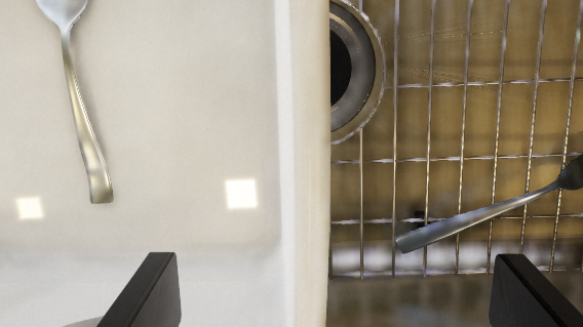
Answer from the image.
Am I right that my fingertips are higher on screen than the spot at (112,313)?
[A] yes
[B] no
[A] yes
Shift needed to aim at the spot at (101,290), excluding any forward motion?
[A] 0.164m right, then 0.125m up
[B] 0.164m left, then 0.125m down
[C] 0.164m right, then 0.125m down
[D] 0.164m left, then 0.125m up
[B] 0.164m left, then 0.125m down
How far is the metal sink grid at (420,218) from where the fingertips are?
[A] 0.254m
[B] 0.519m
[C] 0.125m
[A] 0.254m
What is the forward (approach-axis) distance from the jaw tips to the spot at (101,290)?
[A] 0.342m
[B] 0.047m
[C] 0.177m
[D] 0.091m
[C] 0.177m
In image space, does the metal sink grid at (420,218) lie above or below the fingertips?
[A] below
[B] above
[B] above
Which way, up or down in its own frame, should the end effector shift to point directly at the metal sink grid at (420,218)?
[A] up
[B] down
[B] down
